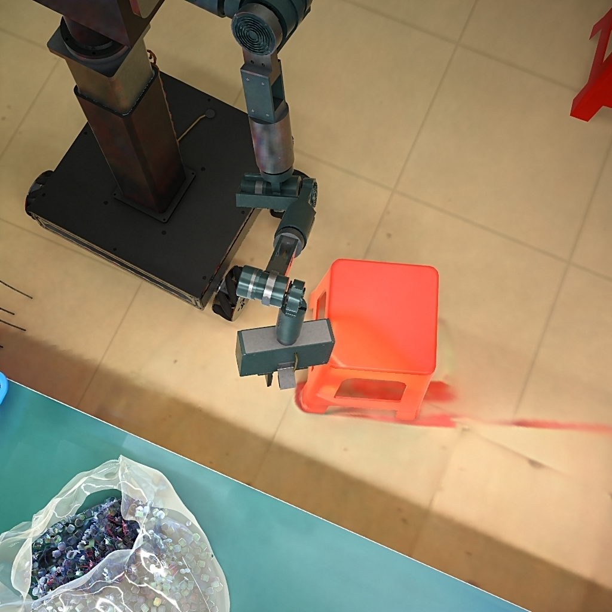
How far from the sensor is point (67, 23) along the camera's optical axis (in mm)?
1414

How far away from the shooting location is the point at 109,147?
185.0 cm

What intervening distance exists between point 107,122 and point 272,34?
72.5 cm

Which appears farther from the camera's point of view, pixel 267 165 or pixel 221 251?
pixel 221 251

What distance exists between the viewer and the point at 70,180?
7.129ft

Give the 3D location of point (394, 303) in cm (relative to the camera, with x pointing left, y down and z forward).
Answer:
(-21.8, -0.5, 190.6)

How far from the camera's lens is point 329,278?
6.389 ft

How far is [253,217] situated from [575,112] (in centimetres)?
116.4

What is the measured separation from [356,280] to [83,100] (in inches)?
29.92

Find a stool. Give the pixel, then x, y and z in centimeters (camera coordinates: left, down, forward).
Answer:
[394, 333], at (-21.6, 6.8, 188.6)

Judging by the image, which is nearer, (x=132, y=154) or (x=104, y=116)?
(x=104, y=116)

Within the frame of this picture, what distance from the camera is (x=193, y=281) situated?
2.106 metres

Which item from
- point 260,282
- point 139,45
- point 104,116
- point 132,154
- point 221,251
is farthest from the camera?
point 221,251

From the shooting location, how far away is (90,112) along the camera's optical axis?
1.694m

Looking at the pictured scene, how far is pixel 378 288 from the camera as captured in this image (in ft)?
6.284

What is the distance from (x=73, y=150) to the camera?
219.8 cm

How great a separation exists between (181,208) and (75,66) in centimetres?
67.1

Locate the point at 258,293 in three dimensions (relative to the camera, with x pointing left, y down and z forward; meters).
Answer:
(0.067, -0.017, 1.093)
